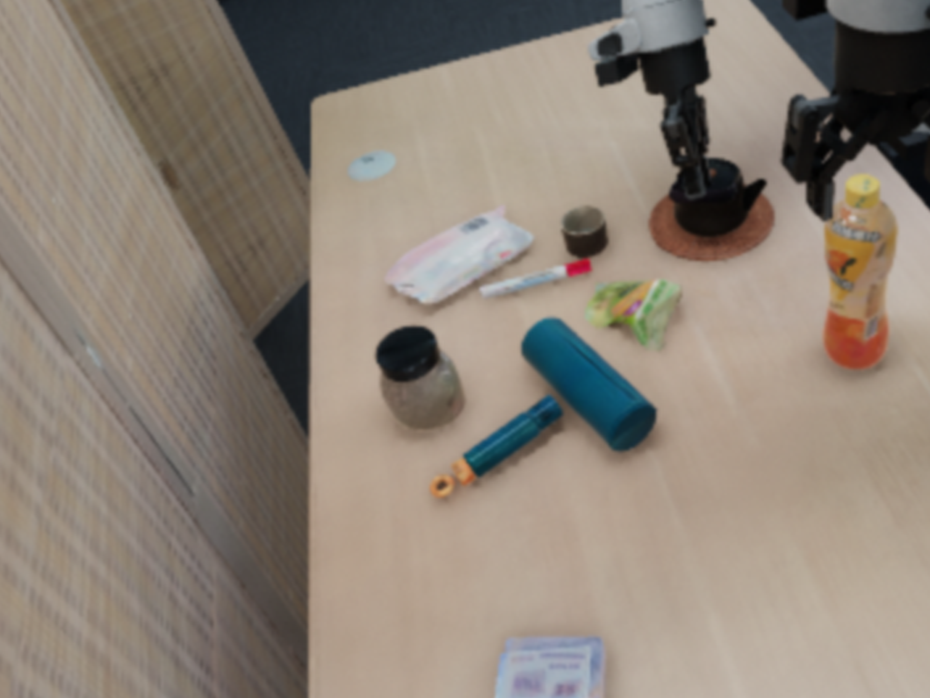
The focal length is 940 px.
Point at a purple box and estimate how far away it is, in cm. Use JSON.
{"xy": [525, 675], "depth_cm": 79.0}
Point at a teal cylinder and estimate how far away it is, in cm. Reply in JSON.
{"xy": [562, 367], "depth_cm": 100.0}
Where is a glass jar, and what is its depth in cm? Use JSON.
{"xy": [404, 404], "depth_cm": 100.7}
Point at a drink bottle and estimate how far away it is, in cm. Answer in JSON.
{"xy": [857, 341], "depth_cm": 96.0}
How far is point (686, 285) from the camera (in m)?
1.142
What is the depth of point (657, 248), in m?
1.201
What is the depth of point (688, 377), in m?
1.034
